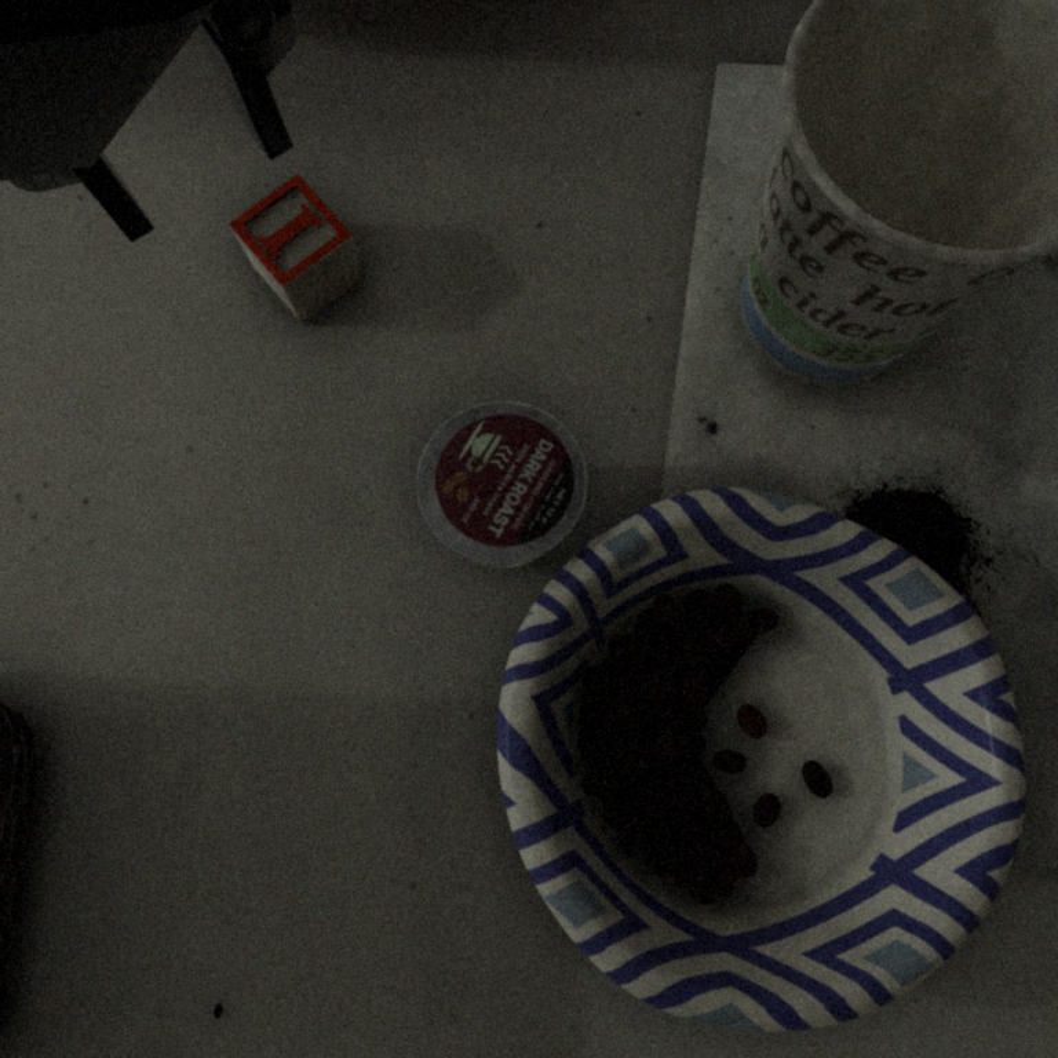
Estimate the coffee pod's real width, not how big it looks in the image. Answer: Around 51 millimeters, I'd say.
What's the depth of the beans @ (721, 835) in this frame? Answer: Looks like 288 millimeters.
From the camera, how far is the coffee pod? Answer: I'd estimate 282 millimeters.
